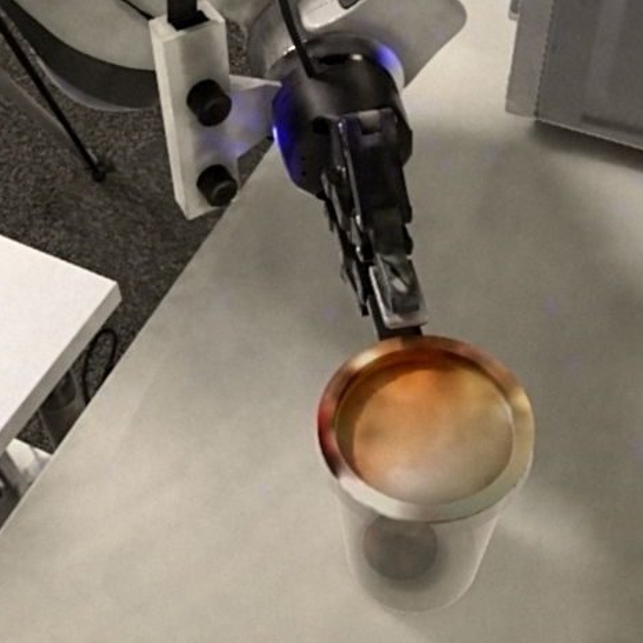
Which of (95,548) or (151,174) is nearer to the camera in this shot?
(95,548)

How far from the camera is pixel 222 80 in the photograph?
2.019 feet

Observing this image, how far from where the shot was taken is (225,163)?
0.662m

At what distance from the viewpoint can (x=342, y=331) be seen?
0.725m

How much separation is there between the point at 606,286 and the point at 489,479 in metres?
0.271

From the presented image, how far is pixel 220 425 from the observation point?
68.5cm

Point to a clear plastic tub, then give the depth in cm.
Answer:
(428, 565), 54.8 cm

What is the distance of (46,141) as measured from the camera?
2.121 m

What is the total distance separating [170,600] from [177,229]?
4.621ft

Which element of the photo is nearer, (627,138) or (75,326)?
(627,138)

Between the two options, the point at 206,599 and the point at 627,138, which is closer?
the point at 206,599

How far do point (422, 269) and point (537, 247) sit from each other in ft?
0.265

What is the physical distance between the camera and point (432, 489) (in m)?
0.513

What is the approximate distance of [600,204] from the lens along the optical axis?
0.787m

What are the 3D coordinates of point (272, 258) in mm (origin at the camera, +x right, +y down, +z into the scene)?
(-33, -42, 763)

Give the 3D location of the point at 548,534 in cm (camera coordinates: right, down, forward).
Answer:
(12.7, 12.0, 63.7)

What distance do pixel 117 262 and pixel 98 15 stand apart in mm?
1301

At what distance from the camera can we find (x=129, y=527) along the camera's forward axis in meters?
0.645
